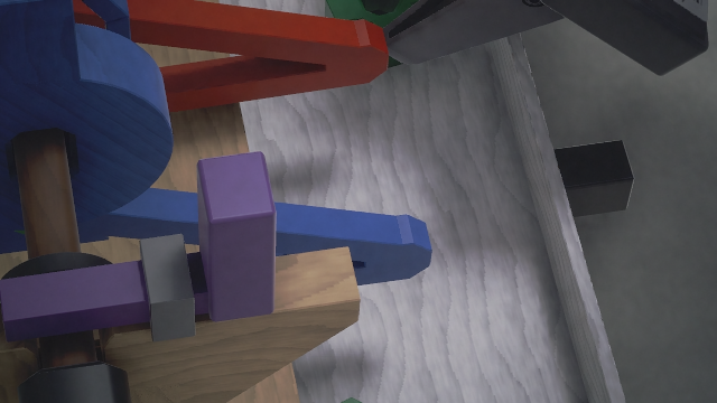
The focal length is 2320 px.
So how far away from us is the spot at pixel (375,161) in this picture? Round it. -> Measured from the camera, the spot at pixel (375,161) is 26 inches away.
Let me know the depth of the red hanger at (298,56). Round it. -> The red hanger at (298,56) appears at a camera distance of 24 inches.
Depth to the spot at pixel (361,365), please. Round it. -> From where the picture was taken, the spot at pixel (361,365) is about 24 inches away.
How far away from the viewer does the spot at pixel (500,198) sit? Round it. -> The spot at pixel (500,198) has a depth from the camera of 25 inches.
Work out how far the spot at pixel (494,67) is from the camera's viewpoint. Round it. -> The distance between the lens and the spot at pixel (494,67) is 26 inches.
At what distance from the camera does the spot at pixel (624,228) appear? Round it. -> The distance between the lens and the spot at pixel (624,228) is 26 inches.
